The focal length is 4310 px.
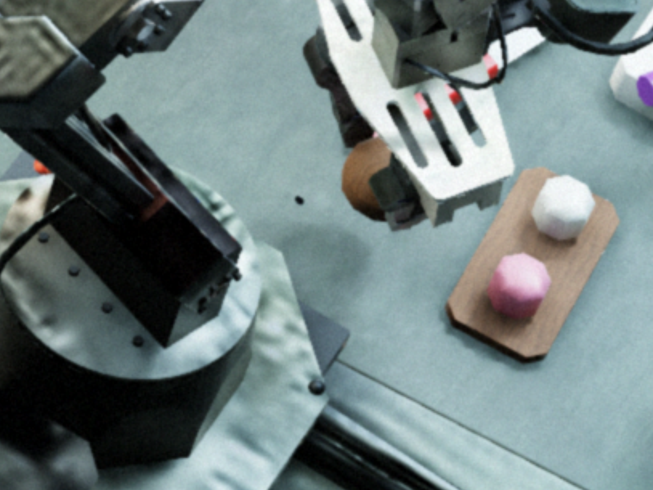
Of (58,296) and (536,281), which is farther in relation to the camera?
(536,281)

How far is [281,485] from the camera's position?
6.796ft

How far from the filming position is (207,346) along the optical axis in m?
1.98

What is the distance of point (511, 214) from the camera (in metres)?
2.18

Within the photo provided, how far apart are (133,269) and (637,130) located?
1.249 feet

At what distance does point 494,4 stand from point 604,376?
239mm

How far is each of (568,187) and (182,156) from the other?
19.5cm

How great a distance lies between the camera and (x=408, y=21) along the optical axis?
1971 millimetres

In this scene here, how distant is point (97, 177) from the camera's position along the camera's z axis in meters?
1.84

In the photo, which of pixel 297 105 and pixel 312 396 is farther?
pixel 297 105

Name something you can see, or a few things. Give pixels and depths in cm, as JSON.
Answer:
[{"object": "pink toy food", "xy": [519, 275], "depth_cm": 212.7}, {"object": "white toy food", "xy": [565, 222], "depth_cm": 215.7}]

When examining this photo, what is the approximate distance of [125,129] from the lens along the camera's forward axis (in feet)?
6.43

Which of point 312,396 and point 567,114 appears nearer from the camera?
point 312,396

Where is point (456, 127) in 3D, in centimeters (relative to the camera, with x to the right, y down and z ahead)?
(6.1, -5.5, 201.2)

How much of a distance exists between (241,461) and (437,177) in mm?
165

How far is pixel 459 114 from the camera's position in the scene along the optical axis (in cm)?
202.3

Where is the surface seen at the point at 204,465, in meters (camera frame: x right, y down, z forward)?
(-0.057, 0.103, 2.026)

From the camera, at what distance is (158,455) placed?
6.617 feet
